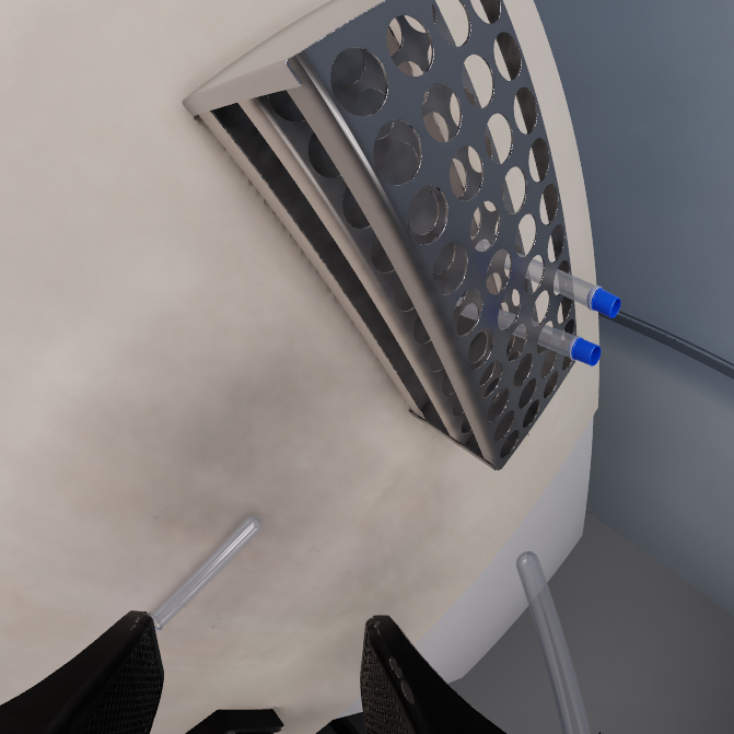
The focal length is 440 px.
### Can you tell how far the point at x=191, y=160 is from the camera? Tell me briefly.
In camera coordinates, the point at x=191, y=160 has a depth of 164 millimetres.

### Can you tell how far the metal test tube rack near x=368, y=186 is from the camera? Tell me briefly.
In camera coordinates, the metal test tube rack near x=368, y=186 has a depth of 127 millimetres.

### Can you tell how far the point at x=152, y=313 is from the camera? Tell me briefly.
In camera coordinates, the point at x=152, y=313 has a depth of 179 millimetres.

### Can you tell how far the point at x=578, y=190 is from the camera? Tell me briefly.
In camera coordinates, the point at x=578, y=190 has a depth of 407 millimetres.

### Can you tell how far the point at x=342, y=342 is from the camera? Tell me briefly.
In camera coordinates, the point at x=342, y=342 has a depth of 265 millimetres.

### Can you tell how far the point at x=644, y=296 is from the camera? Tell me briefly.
In camera coordinates, the point at x=644, y=296 has a depth of 824 millimetres.

